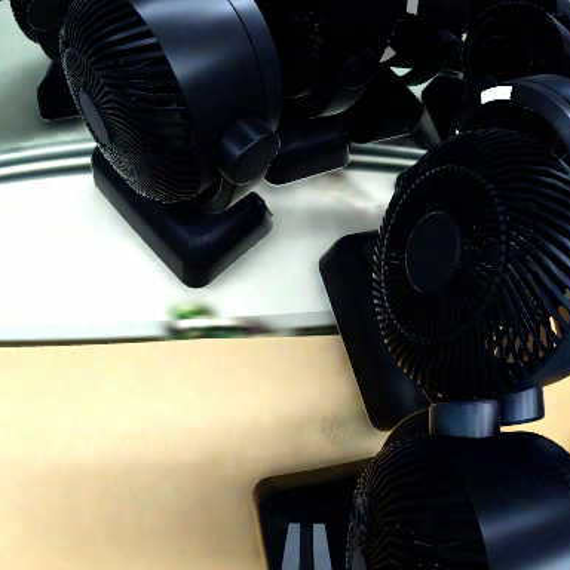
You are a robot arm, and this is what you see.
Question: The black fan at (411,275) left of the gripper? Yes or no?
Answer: no

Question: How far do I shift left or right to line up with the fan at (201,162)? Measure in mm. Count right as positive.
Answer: -63

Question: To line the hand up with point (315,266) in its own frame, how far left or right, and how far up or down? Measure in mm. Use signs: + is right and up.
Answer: 9, 91

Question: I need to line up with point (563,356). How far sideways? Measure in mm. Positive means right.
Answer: 136

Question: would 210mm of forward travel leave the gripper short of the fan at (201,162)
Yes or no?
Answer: no

